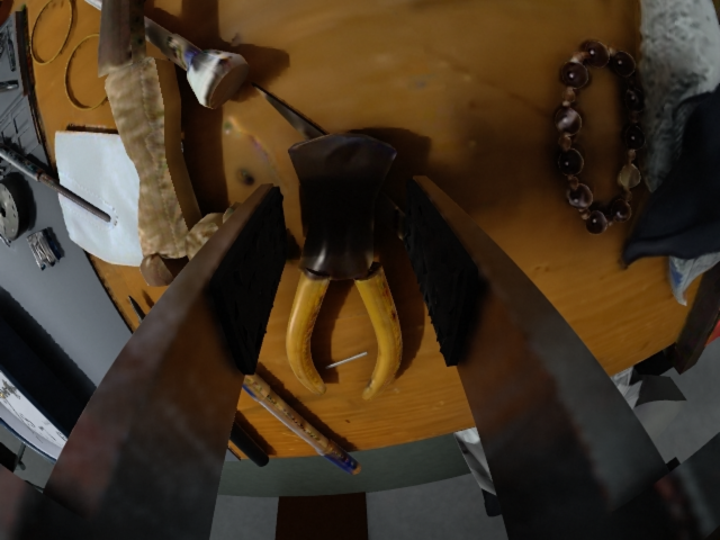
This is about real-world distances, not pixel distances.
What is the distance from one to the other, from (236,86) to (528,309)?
94 millimetres

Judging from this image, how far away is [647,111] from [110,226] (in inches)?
8.42

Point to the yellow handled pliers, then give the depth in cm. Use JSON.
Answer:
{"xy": [338, 187], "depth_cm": 8.7}

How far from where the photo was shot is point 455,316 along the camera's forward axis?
0.169 feet

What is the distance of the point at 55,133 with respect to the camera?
7.4 centimetres

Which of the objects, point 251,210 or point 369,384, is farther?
point 369,384

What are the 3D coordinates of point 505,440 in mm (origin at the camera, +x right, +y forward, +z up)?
(19, 34, -23)

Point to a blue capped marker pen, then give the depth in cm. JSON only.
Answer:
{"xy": [338, 456], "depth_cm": 17.6}

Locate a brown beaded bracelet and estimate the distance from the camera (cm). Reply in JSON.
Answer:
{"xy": [577, 75], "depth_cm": 7.2}

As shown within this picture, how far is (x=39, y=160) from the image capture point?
80 mm

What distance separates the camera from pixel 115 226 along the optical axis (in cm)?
9.8

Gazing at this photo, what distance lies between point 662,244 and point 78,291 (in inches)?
11.37

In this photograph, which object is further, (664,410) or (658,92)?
(664,410)

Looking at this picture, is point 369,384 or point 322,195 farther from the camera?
point 369,384

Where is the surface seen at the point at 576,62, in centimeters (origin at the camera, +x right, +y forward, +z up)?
(7.2, 7.1, 6.9)

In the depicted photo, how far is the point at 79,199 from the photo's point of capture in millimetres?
89

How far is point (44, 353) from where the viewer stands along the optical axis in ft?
0.464

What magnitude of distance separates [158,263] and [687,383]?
1619 mm

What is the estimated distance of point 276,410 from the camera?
0.148 meters

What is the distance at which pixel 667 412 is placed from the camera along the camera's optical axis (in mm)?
248
